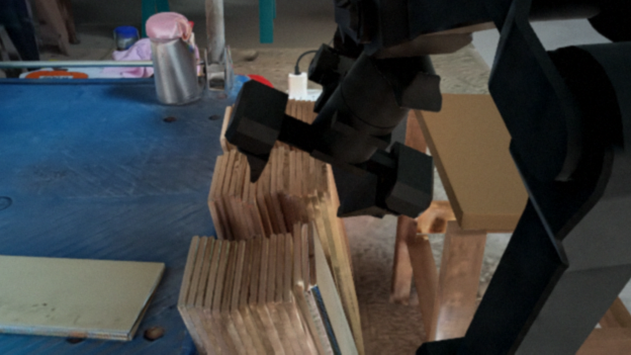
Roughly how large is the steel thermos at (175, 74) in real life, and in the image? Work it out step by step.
Physical size ≈ 11.3 cm
Edge pixels: (172, 38), (179, 104)
Size in the image = √((179 - 172)² + (104 - 38)²) = 66 px
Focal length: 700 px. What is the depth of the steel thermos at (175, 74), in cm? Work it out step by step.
Depth = focal length × physical size / size in the image = 700 × 11.3 / 66 = 119.8 cm
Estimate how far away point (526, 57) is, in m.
0.24
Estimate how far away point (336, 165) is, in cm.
57.8
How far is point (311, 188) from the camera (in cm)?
78.1
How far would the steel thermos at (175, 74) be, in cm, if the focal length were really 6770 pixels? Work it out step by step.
Depth = focal length × physical size / size in the image = 6770 × 11.3 / 66 = 1159.1 cm
